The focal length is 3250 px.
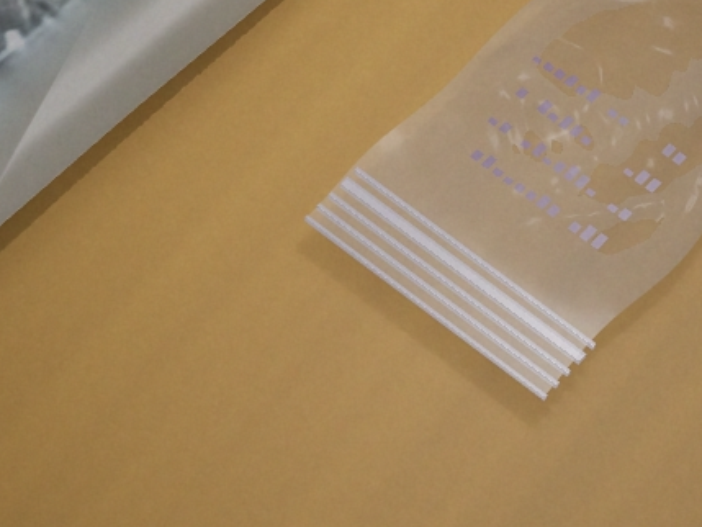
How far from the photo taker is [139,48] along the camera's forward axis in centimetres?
71.4

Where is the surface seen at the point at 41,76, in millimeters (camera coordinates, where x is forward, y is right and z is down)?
(705, -67, -41)

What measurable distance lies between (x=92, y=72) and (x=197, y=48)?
0.086 feet

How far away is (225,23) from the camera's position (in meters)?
0.72

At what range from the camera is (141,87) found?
71.1 centimetres

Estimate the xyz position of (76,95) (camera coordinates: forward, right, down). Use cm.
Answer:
(70.4, -6.0, -3.6)

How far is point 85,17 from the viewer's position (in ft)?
2.35

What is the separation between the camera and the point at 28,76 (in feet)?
2.31

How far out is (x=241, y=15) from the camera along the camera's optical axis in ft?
2.39

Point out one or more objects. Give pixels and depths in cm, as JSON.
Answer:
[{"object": "clear zip plastic bag", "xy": [555, 117], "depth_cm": 71.2}]

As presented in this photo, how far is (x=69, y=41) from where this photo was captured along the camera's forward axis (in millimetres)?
711

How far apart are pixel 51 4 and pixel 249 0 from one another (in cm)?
4.5

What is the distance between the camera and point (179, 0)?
0.72 metres

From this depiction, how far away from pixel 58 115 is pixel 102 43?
0.02 m
